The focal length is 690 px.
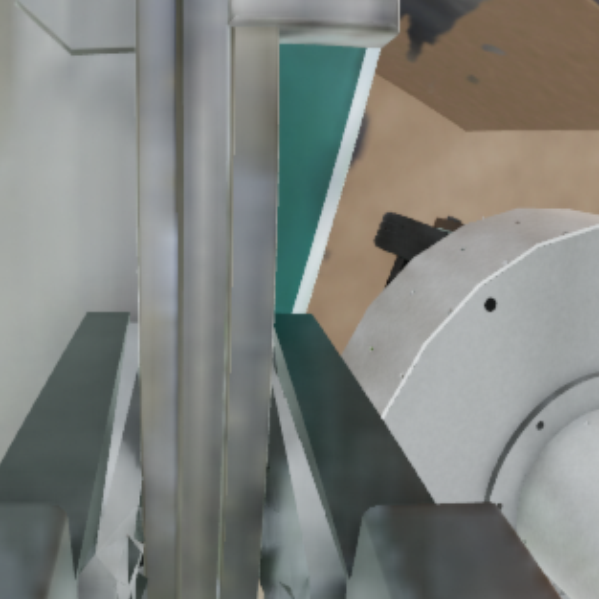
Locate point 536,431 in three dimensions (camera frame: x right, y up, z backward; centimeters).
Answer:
(22.4, -11.5, -61.4)

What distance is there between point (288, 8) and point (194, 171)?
0.01 metres

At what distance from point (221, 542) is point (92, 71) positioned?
0.05 meters

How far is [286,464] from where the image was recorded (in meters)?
0.04

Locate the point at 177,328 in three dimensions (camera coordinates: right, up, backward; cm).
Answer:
(-0.8, -0.2, -4.4)

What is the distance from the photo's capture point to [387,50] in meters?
0.76

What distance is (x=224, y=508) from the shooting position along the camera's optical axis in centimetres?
4.6

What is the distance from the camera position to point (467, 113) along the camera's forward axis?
33.11 inches

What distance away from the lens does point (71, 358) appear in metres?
0.06

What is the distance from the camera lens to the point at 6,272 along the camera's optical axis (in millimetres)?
72

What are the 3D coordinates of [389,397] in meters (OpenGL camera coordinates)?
(0.078, -0.082, -0.586)

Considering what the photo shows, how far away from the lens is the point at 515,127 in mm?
787

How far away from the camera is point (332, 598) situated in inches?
1.34

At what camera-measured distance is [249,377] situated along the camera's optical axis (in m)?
0.04
